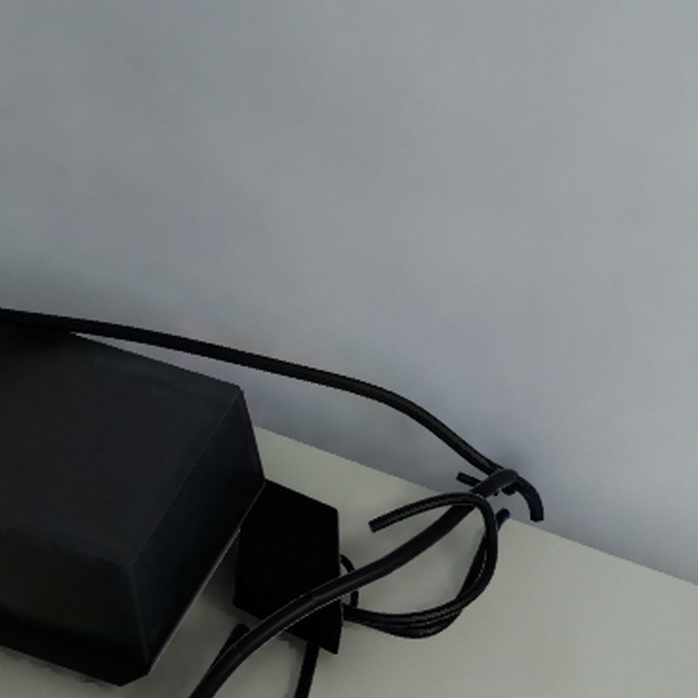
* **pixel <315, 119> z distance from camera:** 651 millimetres
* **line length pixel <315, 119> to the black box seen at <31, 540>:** 193 millimetres
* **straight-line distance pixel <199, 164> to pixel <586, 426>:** 191 millimetres
